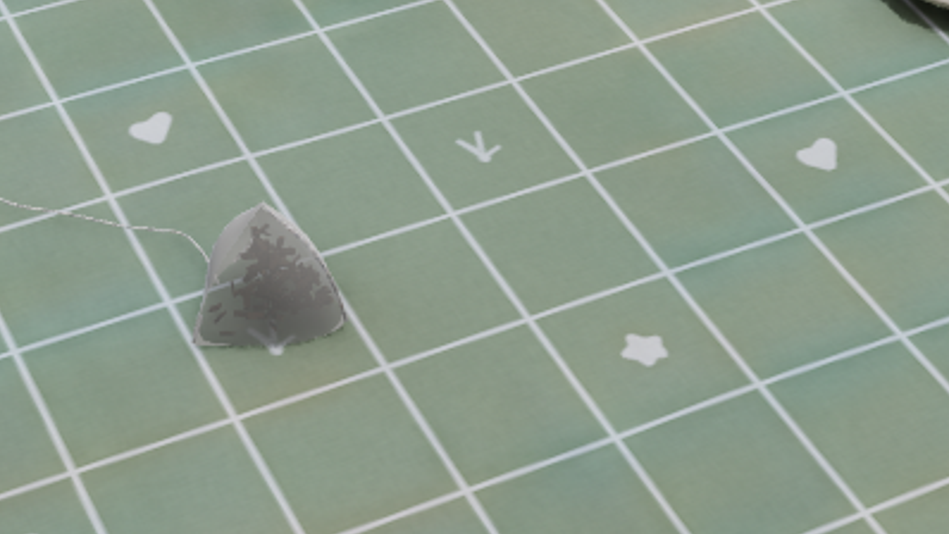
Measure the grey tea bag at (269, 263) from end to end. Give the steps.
Actual size ≈ 4.2 cm
Edge pixels: (269, 205), (269, 345)
Apparent size = 345 - 205 = 140 px
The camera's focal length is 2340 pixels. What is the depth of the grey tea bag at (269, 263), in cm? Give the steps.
Depth = focal length × actual size / apparent size = 2340 × 4.2 / 140 = 70.2 cm
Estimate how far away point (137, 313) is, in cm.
68.8
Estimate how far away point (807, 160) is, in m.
0.747
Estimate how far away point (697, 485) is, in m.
0.638
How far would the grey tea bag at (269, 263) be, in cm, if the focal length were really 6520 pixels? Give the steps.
Depth = focal length × actual size / apparent size = 6520 × 4.2 / 140 = 195.6 cm
